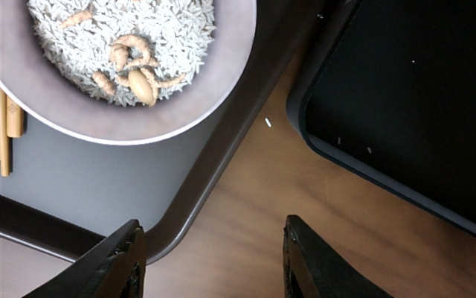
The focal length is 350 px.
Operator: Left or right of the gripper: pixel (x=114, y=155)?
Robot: left
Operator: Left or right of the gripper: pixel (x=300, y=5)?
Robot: right
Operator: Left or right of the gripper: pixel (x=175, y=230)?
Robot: left
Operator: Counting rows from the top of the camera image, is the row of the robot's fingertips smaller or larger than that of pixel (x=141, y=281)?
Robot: Smaller.
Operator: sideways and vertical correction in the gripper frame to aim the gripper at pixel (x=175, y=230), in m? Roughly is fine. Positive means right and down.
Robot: [-0.03, 0.08]
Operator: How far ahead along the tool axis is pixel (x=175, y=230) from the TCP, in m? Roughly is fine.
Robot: 0.09
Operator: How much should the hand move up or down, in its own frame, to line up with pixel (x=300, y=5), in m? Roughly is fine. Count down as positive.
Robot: -0.04
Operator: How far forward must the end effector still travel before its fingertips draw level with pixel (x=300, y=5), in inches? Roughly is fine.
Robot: 6
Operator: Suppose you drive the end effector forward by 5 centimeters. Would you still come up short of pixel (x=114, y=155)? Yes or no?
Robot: Yes.
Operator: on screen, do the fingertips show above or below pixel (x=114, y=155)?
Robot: Below.
